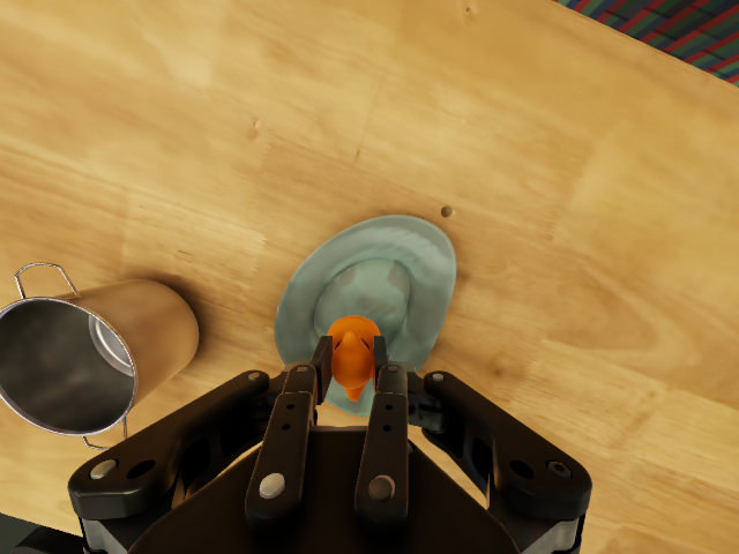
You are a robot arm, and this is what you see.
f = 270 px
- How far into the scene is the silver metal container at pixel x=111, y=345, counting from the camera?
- about 24 cm
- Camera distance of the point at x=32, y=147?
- about 21 cm
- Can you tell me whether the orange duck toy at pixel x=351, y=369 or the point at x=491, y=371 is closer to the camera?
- the orange duck toy at pixel x=351, y=369
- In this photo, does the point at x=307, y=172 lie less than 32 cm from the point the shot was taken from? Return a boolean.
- true
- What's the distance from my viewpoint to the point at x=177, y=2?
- about 19 cm
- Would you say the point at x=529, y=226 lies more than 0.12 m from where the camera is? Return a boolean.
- true
